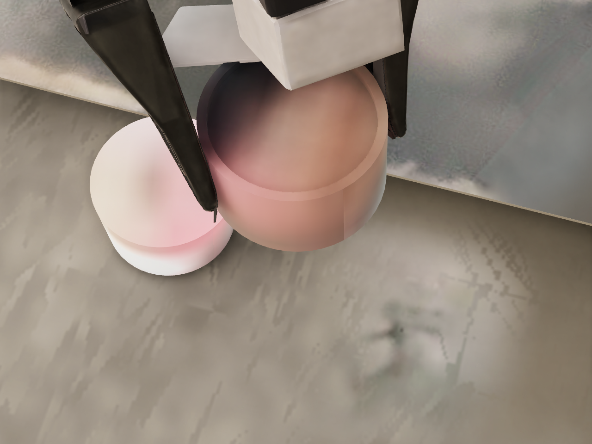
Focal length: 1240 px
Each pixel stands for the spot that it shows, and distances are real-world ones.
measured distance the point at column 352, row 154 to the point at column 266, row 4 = 12 cm
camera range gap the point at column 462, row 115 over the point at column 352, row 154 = 10 cm
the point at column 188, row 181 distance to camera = 38 cm
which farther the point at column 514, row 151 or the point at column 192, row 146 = the point at column 514, row 151
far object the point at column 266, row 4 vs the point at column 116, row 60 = the point at column 116, row 60
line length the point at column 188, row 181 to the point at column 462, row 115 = 13 cm
